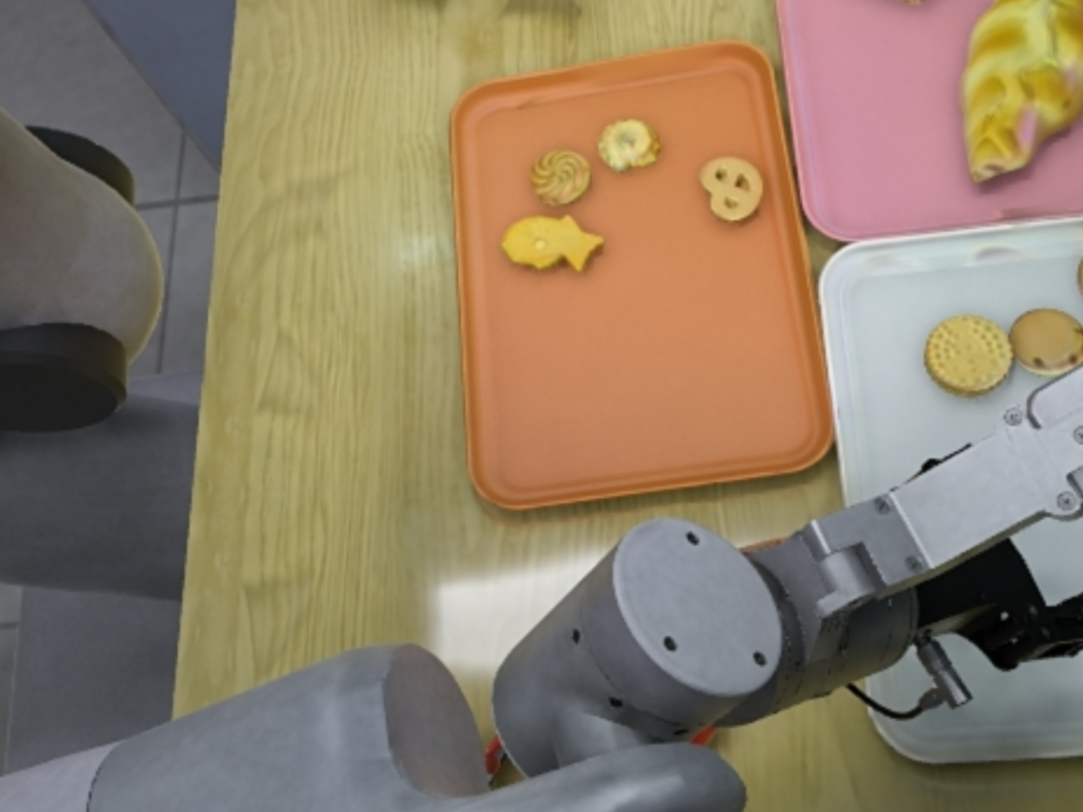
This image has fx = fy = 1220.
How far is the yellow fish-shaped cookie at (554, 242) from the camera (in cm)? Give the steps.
True size ≈ 6.4 cm
Opposite edges: (503, 239), (603, 245)
Size in the image = √((603 − 503)² + (245 − 239)²) = 100 px
Distance from the camera = focal length × true size ÷ size in the image = 1220 × 6.4 ÷ 100 = 78.1 cm
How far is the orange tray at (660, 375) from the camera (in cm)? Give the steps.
True size ≈ 21.9 cm
Opposite edges: (456, 297), (809, 249)
Size in the image = √((809 − 456)² + (297 − 249)²) = 356 px
Distance from the camera = focal length × true size ÷ size in the image = 1220 × 21.9 ÷ 356 = 75.1 cm
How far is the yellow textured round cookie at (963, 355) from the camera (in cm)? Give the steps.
True size ≈ 4.8 cm
Opposite edges: (923, 347), (1009, 364)
Size in the image = √((1009 − 923)² + (364 − 347)²) = 88 px
Distance from the camera = focal length × true size ÷ size in the image = 1220 × 4.8 ÷ 88 = 66.5 cm
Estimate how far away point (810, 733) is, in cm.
64.8
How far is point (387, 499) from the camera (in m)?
0.734
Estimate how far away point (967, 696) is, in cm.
45.4
